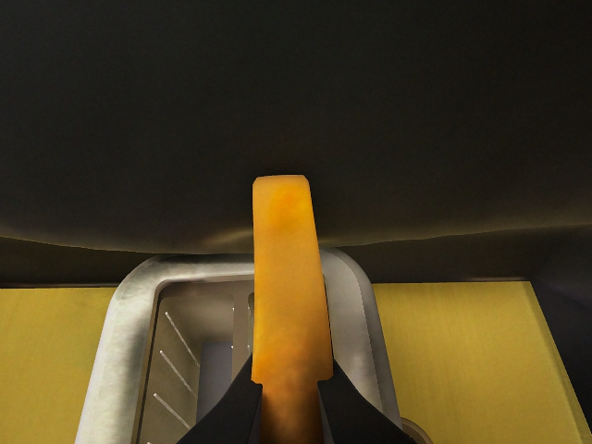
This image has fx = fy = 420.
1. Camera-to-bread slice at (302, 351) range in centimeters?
around 8.9 cm
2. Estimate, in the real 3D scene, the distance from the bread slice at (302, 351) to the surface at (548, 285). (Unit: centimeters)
around 38.2 cm
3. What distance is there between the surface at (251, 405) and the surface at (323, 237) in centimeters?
around 10.8 cm
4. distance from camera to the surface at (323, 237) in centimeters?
around 17.8 cm
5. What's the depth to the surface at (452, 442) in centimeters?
around 30.1 cm
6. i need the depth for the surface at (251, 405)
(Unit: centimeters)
around 7.6 cm
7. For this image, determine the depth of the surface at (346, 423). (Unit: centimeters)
around 6.9 cm
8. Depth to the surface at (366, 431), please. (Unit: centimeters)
around 6.6 cm
